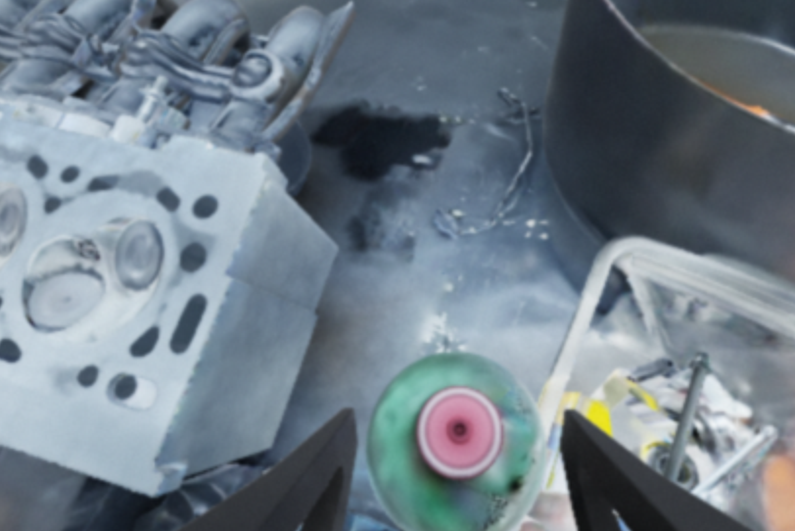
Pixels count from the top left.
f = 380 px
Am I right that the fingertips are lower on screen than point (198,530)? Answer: No.
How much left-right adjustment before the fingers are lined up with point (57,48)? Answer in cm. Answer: It comes to 28.3 centimeters left.
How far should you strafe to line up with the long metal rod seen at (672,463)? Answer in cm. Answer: My estimate is 15.5 centimeters right.
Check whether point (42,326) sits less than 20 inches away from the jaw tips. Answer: yes
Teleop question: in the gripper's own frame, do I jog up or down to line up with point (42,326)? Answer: It's down.
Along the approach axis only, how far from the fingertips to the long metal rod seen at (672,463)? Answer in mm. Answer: The long metal rod seen at (672,463): 111 millimeters.
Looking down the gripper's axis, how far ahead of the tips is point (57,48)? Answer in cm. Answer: 22.4 centimeters ahead.
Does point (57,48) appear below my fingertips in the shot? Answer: No.
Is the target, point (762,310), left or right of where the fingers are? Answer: right
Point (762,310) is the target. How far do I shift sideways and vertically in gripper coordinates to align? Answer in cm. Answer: Go 20.8 centimeters right and 3.8 centimeters down.
